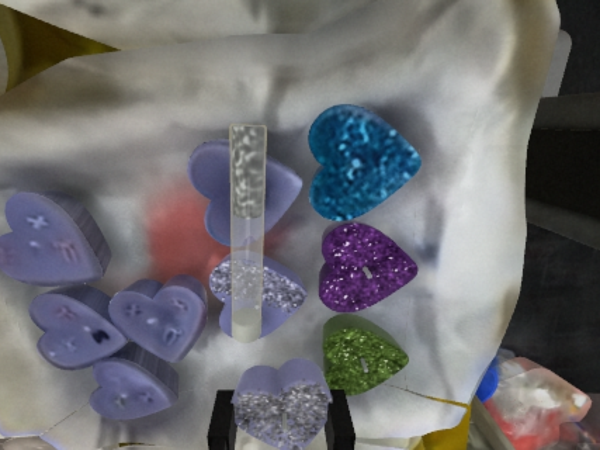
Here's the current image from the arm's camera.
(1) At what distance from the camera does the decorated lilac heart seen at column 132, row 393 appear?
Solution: 0.123 metres.
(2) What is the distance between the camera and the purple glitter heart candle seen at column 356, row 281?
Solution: 0.111 metres.
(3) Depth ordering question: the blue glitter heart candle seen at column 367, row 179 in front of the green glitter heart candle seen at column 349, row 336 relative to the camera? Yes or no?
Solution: Yes.
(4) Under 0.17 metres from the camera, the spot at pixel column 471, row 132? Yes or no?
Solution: Yes.
